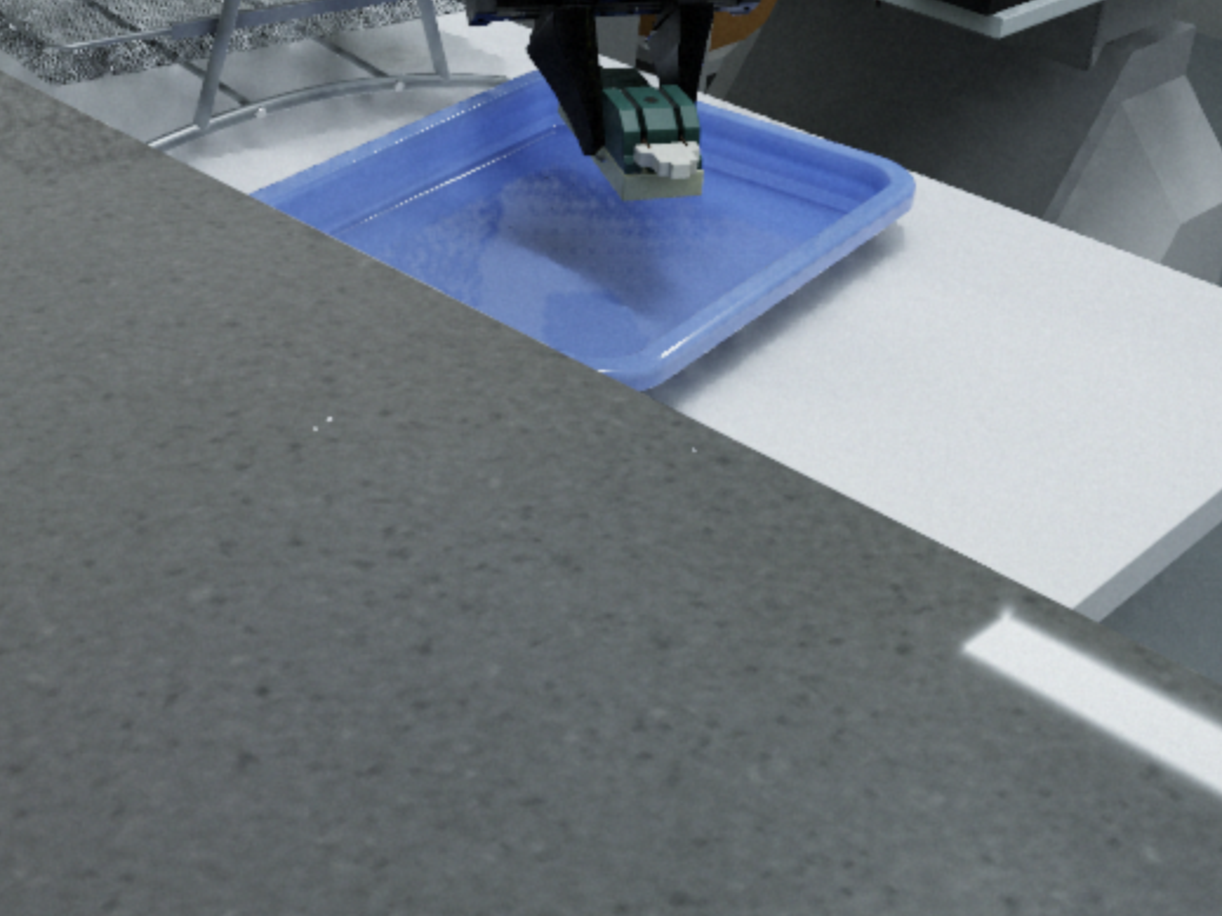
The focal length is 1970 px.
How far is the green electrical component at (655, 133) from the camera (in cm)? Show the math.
True size ≈ 4.8 cm
Edges: (605, 133), (701, 133)
Apparent size = 701 - 605 = 96 px
Distance from the camera = focal length × true size / apparent size = 1970 × 4.8 / 96 = 98.5 cm
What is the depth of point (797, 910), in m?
0.511
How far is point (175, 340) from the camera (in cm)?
74.9
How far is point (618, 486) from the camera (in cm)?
68.2
